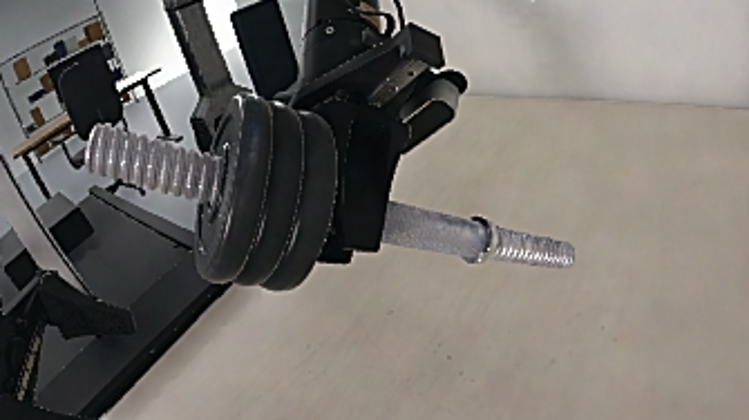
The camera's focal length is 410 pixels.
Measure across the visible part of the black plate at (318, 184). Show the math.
Physical size ≈ 8.1 cm
Edges: (287, 290), (323, 118)
Apparent size = √((323 − 287)² + (290 − 118)²) = 176 px
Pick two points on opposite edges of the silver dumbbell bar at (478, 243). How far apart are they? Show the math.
Physical size ≈ 3.2 cm
Edges: (475, 263), (483, 217)
Apparent size = √((483 − 475)² + (263 − 217)²) = 47 px
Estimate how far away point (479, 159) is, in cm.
64.6
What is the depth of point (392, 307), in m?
0.42
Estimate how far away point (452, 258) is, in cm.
47.1
